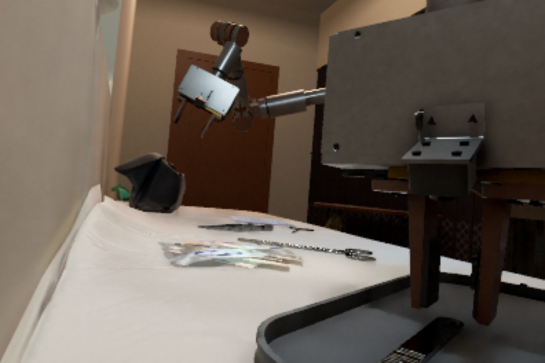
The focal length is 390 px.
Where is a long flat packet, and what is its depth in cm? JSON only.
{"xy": [204, 255], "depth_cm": 32.5}
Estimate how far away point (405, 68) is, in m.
0.213
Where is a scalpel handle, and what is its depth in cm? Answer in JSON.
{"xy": [430, 345], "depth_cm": 16.3}
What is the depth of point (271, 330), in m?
0.160
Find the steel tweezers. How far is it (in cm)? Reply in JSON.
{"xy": [247, 230], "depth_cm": 61.0}
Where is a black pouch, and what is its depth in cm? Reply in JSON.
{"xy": [160, 175], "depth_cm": 84.4}
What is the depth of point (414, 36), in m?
0.211
